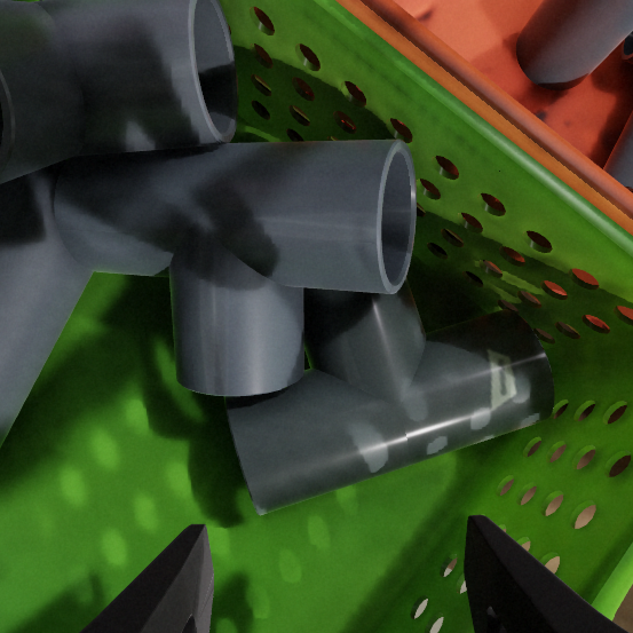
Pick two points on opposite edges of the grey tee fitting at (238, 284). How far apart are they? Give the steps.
Real size ≈ 6.6 cm
Edge pixels: (233, 143), (242, 395)
Size in the image = √((242 − 233)² + (395 − 143)²) = 252 px
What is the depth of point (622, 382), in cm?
16.3
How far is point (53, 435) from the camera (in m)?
0.195
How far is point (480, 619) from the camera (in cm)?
9.6
